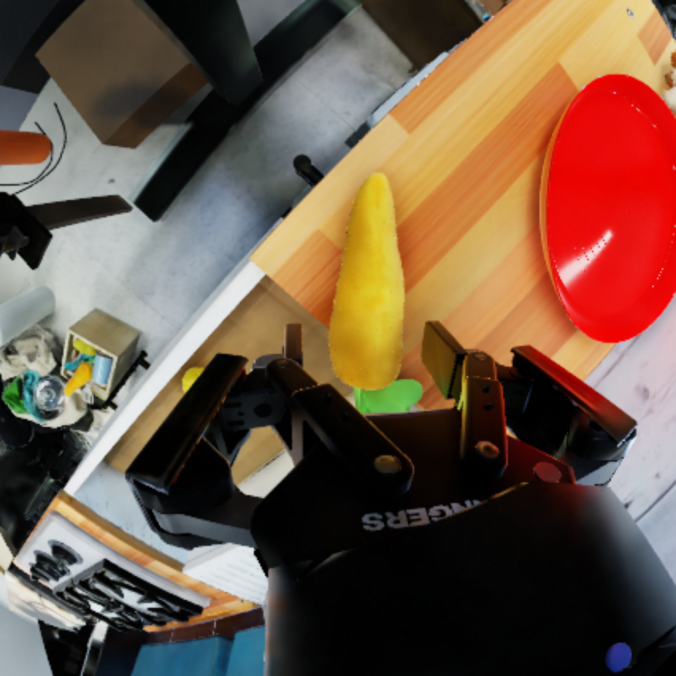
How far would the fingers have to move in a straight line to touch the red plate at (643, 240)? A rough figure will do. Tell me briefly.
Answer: About 23 centimeters.
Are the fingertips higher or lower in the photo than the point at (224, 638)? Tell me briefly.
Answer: In the photo, the fingertips appear higher than the point at (224, 638).
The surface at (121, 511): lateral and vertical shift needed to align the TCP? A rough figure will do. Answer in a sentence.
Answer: Translate 23 centimeters left and 25 centimeters down.
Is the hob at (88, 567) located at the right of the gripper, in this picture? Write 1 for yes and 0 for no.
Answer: 0
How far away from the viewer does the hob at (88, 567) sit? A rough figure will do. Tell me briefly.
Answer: Looks like 30 centimeters.
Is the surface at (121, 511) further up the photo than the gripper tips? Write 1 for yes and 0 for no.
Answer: 0.
